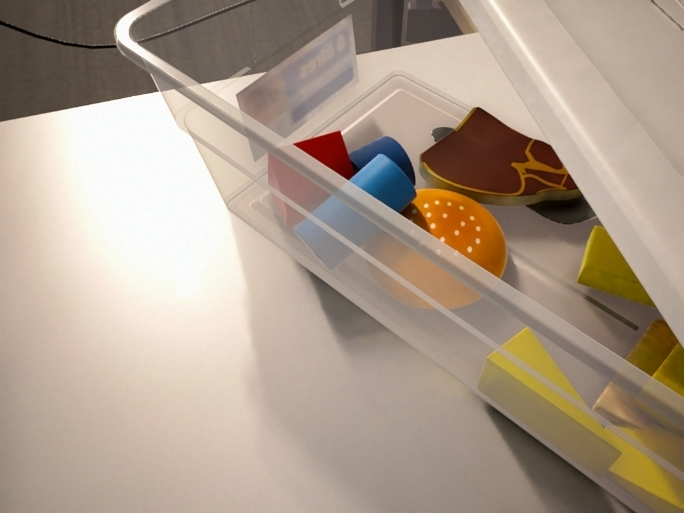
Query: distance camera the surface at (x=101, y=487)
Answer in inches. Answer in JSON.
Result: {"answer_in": 10.9}
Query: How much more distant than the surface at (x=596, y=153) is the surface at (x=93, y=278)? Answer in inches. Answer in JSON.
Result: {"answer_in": 4.9}
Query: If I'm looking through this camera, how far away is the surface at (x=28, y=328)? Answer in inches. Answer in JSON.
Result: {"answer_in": 12.8}
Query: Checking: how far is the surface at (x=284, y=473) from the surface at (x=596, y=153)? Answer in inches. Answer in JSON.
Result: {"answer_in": 6.9}
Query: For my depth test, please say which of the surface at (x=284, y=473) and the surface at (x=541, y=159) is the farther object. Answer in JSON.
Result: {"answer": "surface at (x=541, y=159)"}
